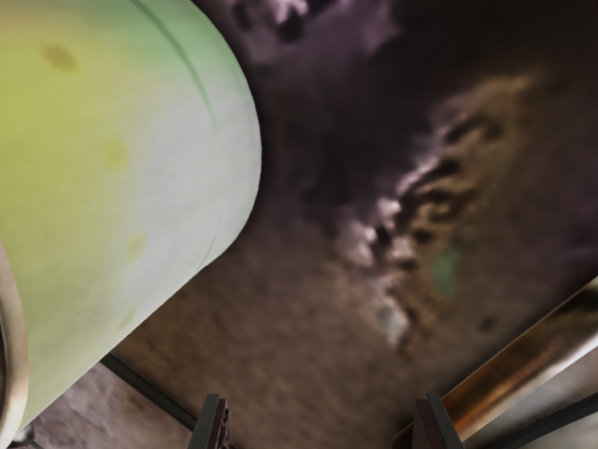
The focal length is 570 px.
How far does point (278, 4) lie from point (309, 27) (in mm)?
16

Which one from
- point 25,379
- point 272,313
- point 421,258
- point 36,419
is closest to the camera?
point 25,379

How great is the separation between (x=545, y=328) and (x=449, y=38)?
0.408ft

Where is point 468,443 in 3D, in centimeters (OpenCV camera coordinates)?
(8.7, 11.2, 28.9)

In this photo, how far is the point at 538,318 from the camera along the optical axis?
251 mm

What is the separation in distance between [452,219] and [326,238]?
0.060 meters

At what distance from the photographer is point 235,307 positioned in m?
0.308

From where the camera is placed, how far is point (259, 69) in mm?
253

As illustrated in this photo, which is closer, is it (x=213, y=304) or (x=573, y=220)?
(x=573, y=220)

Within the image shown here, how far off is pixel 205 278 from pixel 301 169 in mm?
87

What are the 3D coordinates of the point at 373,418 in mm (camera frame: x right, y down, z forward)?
(40, 105, 304)

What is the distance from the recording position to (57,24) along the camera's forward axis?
0.574 ft

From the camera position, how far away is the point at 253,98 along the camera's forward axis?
25.9 centimetres

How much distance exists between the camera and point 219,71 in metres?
0.239

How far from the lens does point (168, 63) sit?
0.210 meters

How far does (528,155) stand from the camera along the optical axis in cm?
22.7

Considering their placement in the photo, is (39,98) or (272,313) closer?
(39,98)

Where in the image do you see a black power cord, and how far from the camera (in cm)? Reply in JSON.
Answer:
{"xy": [531, 433], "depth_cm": 26.4}
